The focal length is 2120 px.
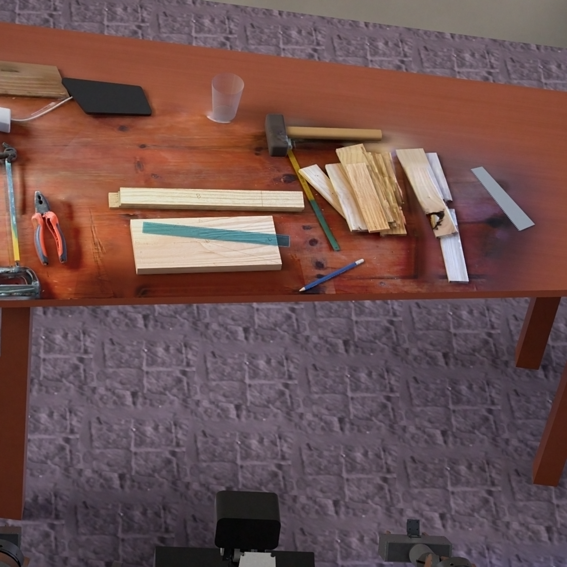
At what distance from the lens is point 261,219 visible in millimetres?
4549

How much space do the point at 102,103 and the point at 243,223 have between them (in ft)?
1.544

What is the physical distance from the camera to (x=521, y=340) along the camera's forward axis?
5446 millimetres

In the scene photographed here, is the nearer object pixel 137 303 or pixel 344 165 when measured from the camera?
pixel 137 303

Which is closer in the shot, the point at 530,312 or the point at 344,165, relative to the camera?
the point at 344,165

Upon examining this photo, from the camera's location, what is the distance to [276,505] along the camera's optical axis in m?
3.585

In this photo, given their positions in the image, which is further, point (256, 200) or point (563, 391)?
point (563, 391)

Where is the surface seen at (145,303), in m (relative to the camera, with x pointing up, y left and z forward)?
(-0.041, 0.287, 4.395)

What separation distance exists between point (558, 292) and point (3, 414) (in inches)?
49.11

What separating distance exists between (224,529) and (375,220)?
1192mm

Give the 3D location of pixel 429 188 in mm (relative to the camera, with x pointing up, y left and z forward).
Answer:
(208, -323, 4679)

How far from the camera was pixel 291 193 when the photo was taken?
15.117 feet

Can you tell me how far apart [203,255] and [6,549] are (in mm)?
908

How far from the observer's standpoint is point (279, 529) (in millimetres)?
3564

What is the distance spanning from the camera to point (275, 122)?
4730 millimetres

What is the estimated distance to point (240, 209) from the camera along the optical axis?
15.008ft

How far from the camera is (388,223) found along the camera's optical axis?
4.587 metres
